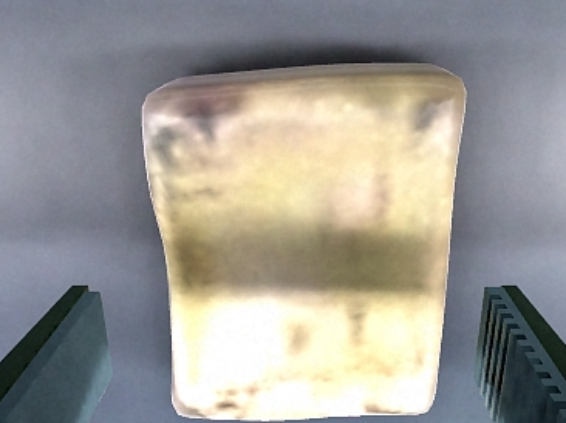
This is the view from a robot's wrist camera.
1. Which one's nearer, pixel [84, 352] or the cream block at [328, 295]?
Pixel [84, 352]
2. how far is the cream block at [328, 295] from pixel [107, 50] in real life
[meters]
Roughly 0.085 m
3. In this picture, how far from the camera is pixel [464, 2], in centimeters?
Roughly 14.8 cm
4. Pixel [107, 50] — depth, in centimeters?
Roughly 15.7 cm
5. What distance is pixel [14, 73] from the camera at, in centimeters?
Roughly 16.0 cm
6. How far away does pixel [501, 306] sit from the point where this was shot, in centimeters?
Roughly 12.0 cm
